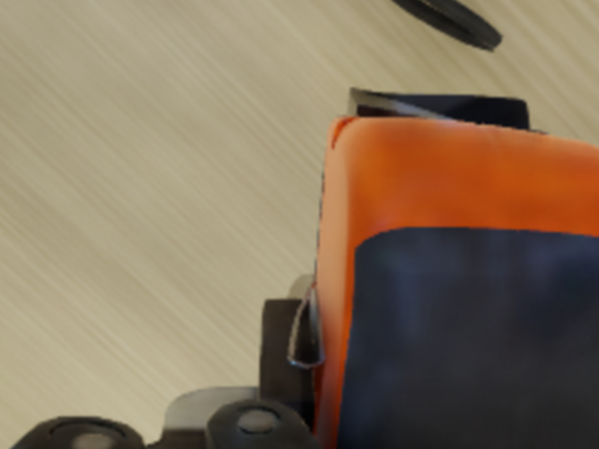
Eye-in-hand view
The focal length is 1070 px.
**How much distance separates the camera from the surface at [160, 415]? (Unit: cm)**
Depth: 30.6cm.

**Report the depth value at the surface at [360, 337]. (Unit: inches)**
5.0in or so.

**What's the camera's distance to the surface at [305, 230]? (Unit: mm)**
About 292mm.

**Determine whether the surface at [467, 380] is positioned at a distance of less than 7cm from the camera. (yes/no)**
no

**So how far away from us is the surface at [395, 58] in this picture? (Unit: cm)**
Close to 27.9cm.

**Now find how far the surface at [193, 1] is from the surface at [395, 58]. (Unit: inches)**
roughly 2.1in

